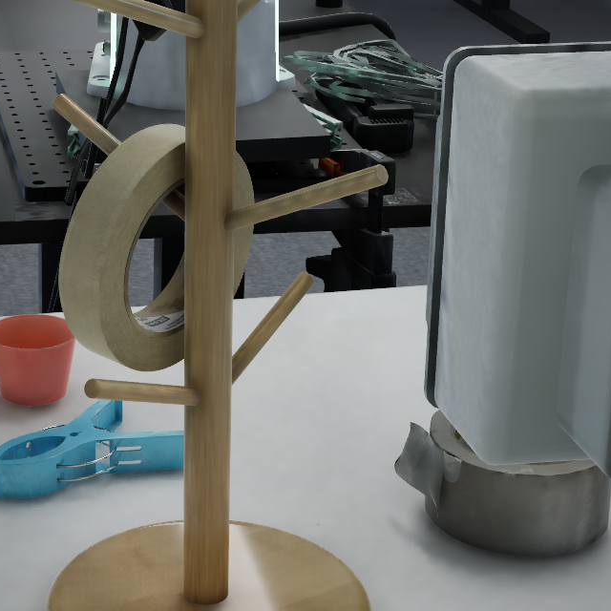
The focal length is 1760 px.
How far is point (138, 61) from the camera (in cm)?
152.4
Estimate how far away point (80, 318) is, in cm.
80.3
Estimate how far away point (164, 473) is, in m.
1.04
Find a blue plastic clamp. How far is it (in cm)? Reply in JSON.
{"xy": [91, 428], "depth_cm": 104.1}
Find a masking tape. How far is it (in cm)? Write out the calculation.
Location: (145, 156)
Edges: (121, 143), (121, 364)
Size in pixels = 364 - 143 = 221 px
Real size ≈ 10.2 cm
Distance from the camera = focal length · real size / size in pixels = 1760 · 10.2 / 221 = 81.2 cm
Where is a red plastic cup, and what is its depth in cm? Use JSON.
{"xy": [45, 368], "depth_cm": 110.7}
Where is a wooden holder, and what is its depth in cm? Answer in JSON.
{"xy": [244, 570], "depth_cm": 90.7}
